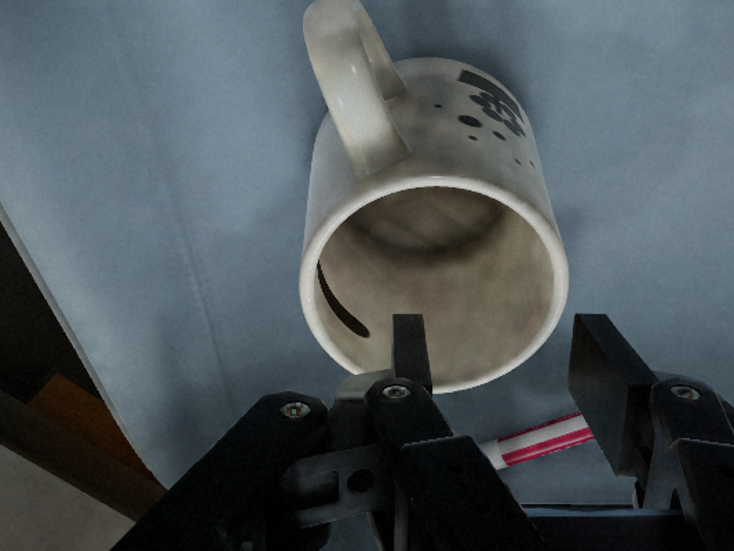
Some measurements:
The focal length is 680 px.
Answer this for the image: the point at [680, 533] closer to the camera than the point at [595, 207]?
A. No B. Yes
B
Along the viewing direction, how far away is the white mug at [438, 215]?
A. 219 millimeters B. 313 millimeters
B
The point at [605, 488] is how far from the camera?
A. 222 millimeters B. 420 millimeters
B
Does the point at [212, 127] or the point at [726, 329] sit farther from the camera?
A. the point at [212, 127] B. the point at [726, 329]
B
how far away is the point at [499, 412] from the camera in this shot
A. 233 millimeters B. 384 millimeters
B
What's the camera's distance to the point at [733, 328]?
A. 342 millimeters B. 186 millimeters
A
